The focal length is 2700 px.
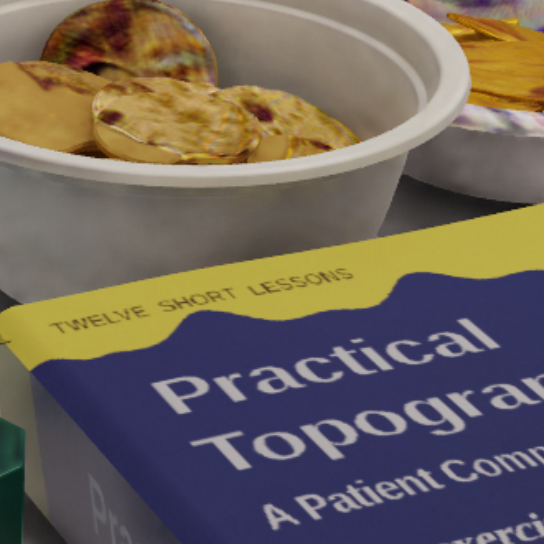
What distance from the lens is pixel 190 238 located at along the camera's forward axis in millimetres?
650

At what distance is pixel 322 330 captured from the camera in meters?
0.599

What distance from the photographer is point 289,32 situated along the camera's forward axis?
0.752 m

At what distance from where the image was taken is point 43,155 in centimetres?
63.2

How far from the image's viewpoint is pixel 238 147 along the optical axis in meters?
0.706

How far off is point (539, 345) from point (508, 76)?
212 millimetres

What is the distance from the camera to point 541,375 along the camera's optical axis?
1.924 ft

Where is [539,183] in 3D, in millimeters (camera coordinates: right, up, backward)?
(75, 25, -757)

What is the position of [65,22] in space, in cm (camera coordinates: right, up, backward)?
(-5.7, 6.9, -74.8)

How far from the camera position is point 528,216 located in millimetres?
656

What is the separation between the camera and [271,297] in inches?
24.08

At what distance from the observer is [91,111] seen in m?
0.727

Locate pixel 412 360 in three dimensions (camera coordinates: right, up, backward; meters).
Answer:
(0.031, -0.019, -0.589)
